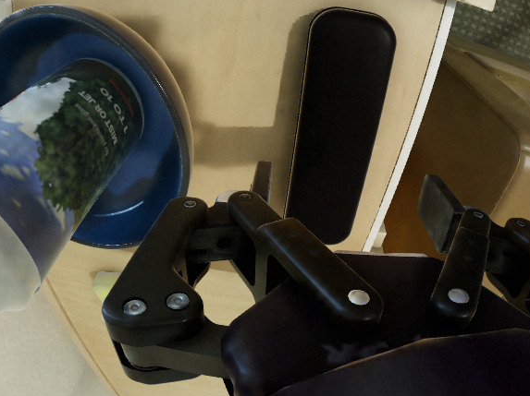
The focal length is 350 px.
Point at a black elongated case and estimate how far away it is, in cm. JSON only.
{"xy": [338, 41], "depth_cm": 19.6}
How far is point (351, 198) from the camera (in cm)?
24.9
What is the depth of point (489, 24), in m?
0.795
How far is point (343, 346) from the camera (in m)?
0.066
